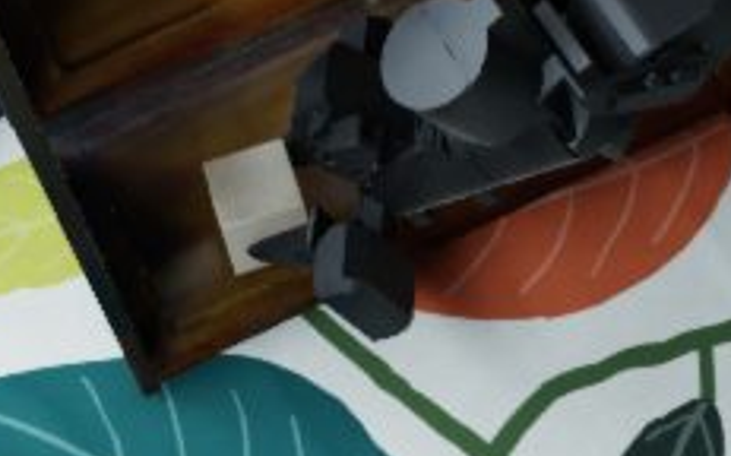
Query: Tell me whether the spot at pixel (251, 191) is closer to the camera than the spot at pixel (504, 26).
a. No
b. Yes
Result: a.
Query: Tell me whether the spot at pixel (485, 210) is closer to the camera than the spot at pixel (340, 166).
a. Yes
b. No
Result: b.
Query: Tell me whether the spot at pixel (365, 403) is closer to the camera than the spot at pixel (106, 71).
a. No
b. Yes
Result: a.
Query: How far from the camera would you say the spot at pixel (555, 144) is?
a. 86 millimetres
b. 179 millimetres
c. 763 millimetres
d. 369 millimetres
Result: c.
